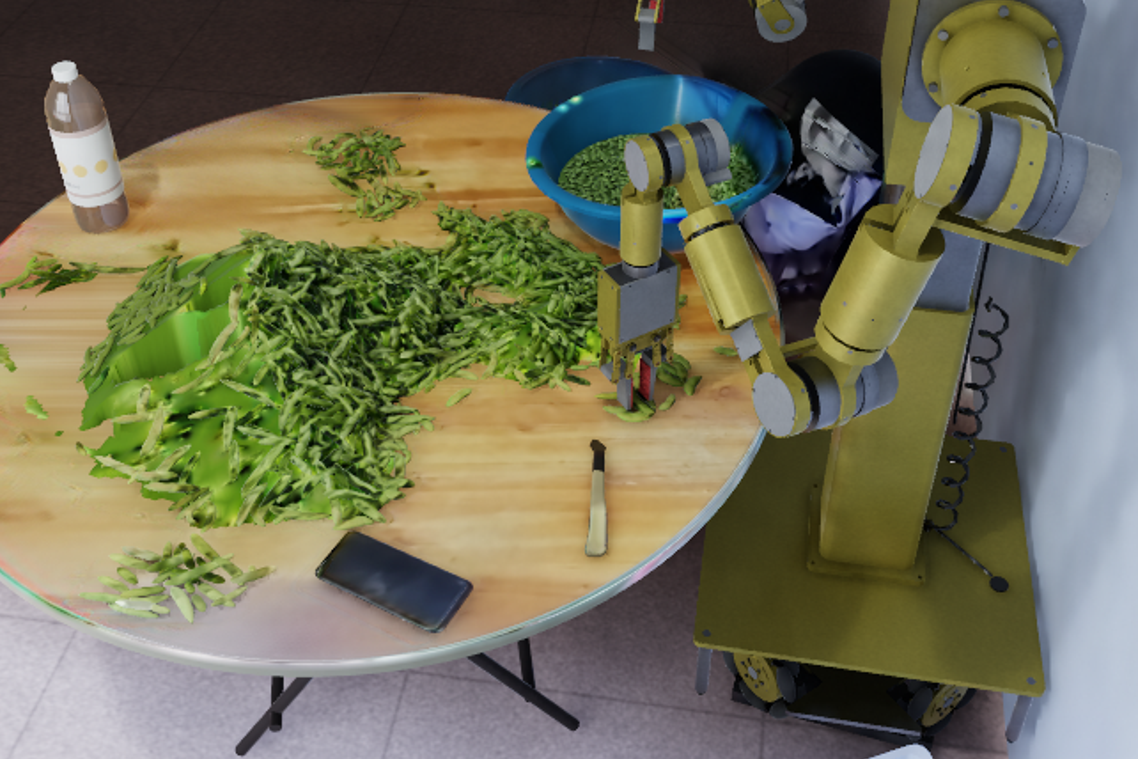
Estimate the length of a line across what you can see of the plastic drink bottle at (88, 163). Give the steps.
Real size ≈ 27.0 cm
Opposite edges: (63, 62), (105, 231)
Apparent size = √((105 - 63)² + (231 - 62)²) = 174 px
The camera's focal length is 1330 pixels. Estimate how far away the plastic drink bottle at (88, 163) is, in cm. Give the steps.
Distance = focal length · real size / apparent size = 1330 · 27.0 / 174 = 206.4 cm
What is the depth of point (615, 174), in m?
2.032
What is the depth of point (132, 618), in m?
1.457
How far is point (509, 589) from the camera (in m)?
1.479
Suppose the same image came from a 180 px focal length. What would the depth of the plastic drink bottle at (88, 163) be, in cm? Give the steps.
Distance = focal length · real size / apparent size = 180 · 27.0 / 174 = 27.9 cm
